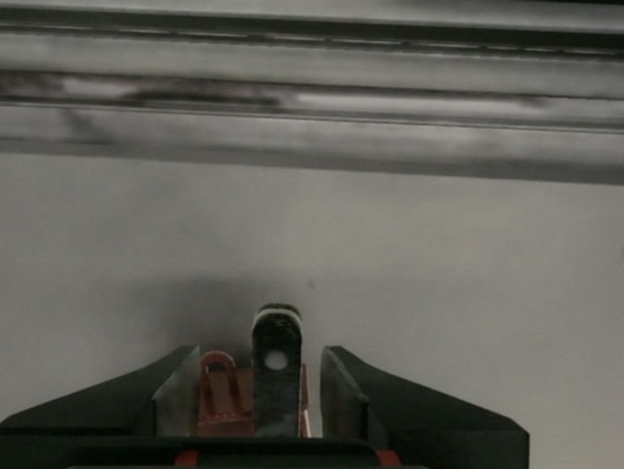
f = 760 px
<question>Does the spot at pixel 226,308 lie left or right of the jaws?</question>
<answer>For the spot at pixel 226,308, it's left.</answer>
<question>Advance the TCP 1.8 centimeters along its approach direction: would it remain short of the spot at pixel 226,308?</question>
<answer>yep</answer>
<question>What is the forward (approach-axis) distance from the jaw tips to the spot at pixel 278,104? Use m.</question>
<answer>I'd say 0.029 meters.</answer>
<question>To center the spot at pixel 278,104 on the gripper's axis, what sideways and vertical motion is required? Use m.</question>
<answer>Go 0.004 meters to the right and 0.079 meters up.</answer>
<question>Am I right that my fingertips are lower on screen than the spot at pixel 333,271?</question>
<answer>Yep.</answer>
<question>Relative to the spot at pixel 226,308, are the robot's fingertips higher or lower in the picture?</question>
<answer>In the picture, the robot's fingertips appear lower than the spot at pixel 226,308.</answer>
